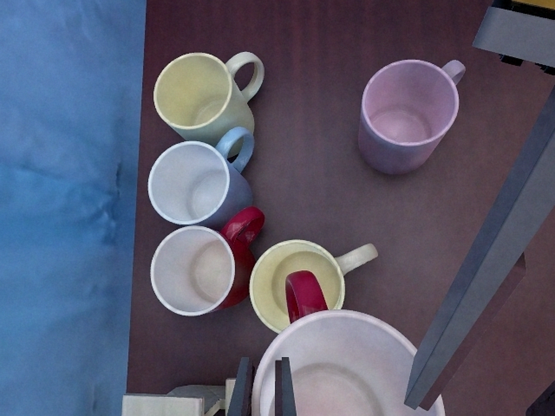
Which is closer to the gripper's fingertips, the red mug at column 199, row 286 or the mug at column 201, row 108? the red mug
State whether the light blue mug at column 199, row 178 appears left or right of the gripper. left
What is the distance between the camera and the pink mug at column 410, row 111? (in cm) A rough figure will do. 42 cm
